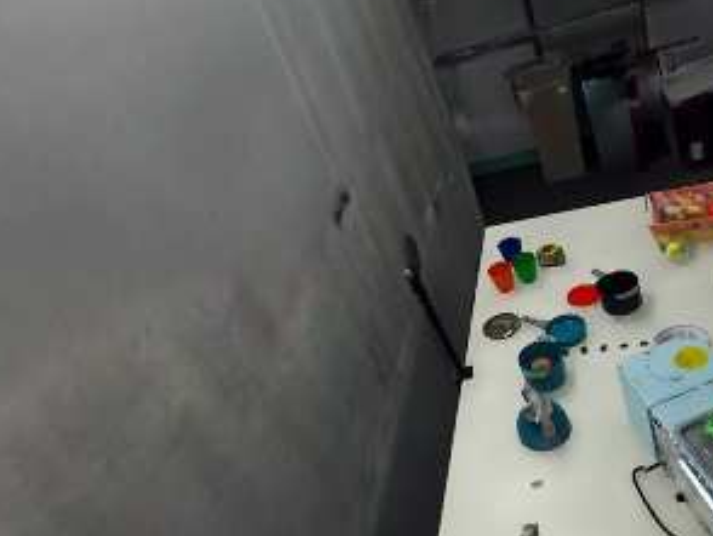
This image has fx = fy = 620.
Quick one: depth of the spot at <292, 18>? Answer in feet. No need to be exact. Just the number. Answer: 6
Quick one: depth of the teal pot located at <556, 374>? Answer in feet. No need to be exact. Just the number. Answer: 5
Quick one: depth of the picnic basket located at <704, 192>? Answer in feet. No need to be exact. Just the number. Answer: 6
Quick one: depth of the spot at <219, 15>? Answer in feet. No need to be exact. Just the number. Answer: 5
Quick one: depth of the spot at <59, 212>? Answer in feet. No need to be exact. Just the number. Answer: 3
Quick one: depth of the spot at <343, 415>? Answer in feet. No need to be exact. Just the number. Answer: 5
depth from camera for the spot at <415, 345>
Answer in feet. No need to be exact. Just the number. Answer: 7
